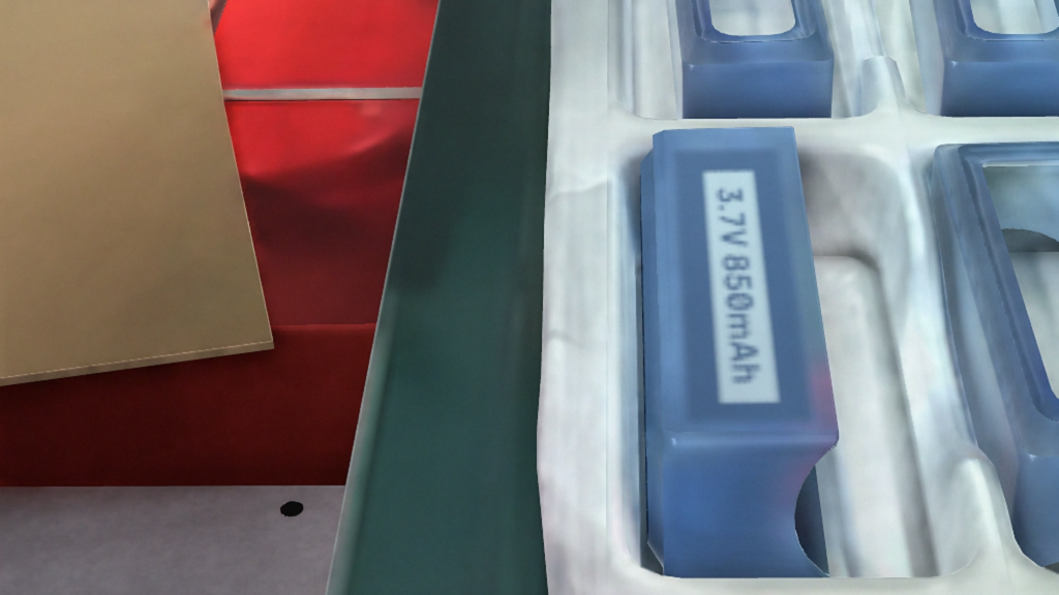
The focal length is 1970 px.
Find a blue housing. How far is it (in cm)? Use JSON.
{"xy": [759, 397], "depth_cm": 25.6}
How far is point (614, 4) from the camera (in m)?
0.365
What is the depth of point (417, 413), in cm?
30.4
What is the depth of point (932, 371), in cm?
28.7
